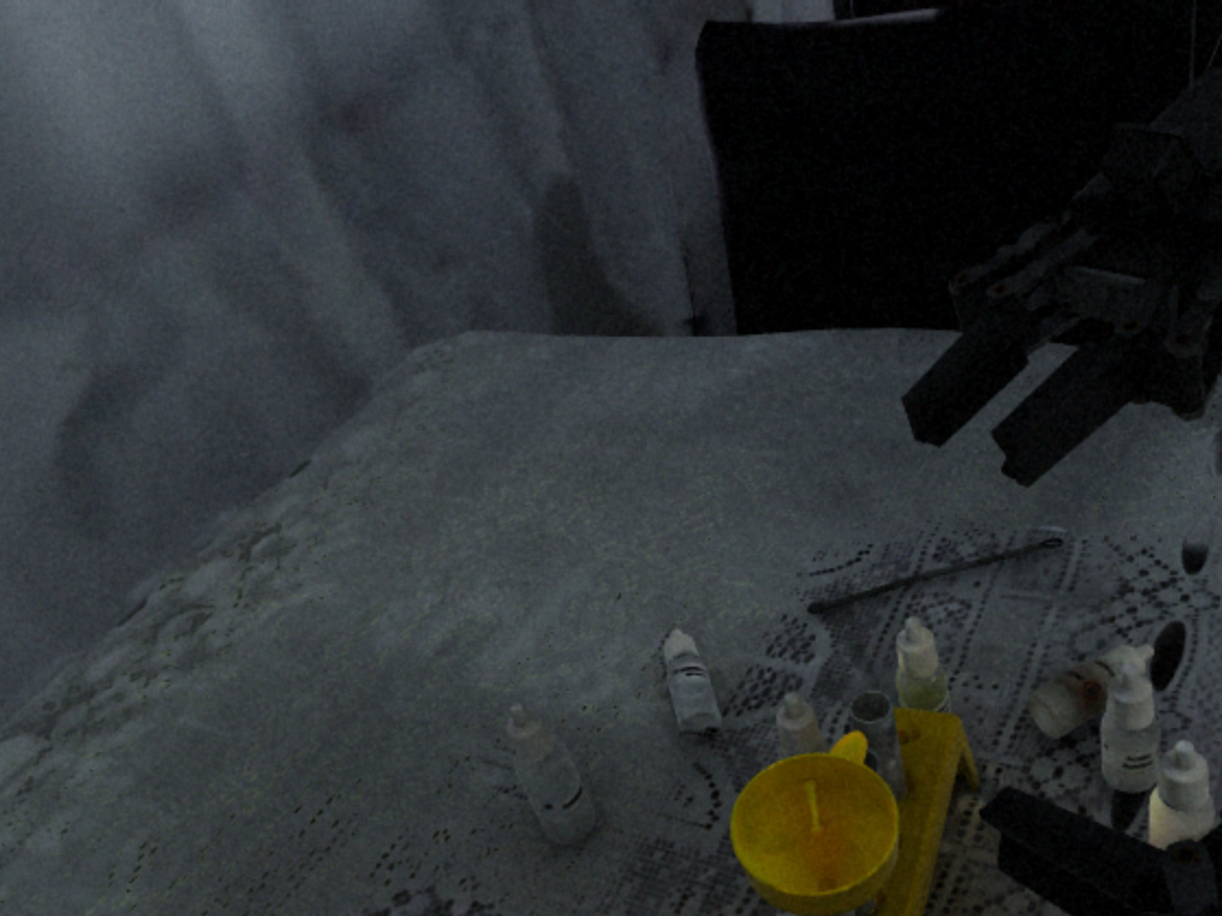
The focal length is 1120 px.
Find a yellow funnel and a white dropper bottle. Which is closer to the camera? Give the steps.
Yellow funnel: pixel (840, 827), depth ≈ 37.4 cm
White dropper bottle: pixel (1129, 774), depth ≈ 48.4 cm
Compare the depths: 37.4 < 48.4
Closer to the camera: yellow funnel
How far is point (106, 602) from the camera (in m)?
0.946
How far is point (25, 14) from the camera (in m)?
0.838
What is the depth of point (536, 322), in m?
1.366
